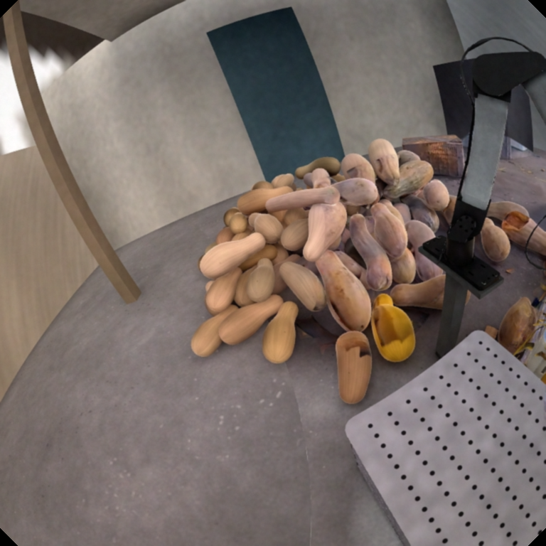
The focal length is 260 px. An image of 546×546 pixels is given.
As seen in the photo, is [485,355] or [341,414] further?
[341,414]

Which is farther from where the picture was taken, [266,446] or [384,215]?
[384,215]

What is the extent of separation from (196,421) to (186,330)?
48.6 cm

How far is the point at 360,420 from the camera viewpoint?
1.180 ft

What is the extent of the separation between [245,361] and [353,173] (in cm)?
92.3

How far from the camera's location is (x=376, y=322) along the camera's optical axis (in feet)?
2.326

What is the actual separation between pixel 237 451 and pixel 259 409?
0.150 m

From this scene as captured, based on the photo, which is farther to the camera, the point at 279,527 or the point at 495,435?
the point at 279,527

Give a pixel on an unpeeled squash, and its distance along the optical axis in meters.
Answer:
(343,298), 0.784 meters

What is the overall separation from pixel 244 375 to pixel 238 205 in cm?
87.1

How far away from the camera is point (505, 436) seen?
0.713ft

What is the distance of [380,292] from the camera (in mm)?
929

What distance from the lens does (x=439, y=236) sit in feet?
1.735

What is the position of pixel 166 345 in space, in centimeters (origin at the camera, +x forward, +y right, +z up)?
(109.1, -49.2, -33.4)

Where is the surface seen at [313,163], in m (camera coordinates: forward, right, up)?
(1.472, 0.247, 0.670)

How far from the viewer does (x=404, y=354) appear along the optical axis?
2.031 feet

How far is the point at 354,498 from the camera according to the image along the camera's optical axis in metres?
0.419

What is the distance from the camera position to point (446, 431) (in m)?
0.280
